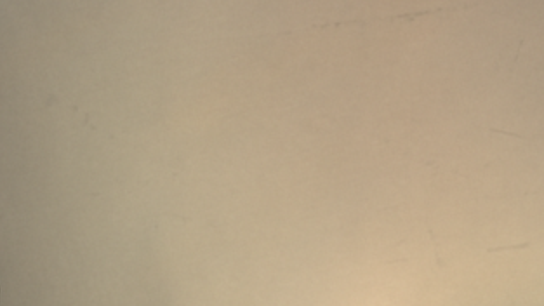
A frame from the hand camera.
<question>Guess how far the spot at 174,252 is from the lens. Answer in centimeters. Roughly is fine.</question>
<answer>43</answer>
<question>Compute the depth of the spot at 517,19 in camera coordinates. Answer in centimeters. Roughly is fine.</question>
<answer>41</answer>
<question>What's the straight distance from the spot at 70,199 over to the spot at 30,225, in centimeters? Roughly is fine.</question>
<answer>2</answer>
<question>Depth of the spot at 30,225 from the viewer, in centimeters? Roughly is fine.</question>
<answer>42</answer>
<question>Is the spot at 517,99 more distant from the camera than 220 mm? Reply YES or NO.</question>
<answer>YES.</answer>
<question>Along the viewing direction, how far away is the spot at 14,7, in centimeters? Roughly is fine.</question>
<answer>41</answer>
